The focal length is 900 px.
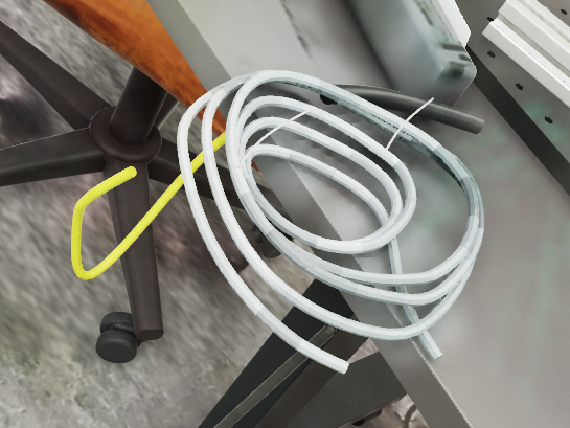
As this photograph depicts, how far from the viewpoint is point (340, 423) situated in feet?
3.853

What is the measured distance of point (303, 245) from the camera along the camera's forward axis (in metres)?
1.460

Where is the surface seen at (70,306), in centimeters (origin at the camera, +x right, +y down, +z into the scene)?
(-28.6, 12.3, 120.1)

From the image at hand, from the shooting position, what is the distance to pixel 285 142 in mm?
408

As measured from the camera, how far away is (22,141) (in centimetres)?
134.4

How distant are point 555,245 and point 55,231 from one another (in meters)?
0.940

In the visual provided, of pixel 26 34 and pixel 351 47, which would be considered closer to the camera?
pixel 351 47

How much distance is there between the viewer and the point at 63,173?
1227 mm

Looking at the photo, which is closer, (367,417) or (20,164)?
(20,164)

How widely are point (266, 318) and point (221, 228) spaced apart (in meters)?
1.068

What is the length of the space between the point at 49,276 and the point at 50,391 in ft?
0.567

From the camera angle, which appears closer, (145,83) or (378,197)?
(378,197)

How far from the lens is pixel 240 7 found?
0.459 metres

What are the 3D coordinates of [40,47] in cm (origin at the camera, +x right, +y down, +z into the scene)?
(-40.5, -27.6, 148.8)

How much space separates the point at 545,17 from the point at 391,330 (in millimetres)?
246

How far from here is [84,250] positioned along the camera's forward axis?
4.159 feet

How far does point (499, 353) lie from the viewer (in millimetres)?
381
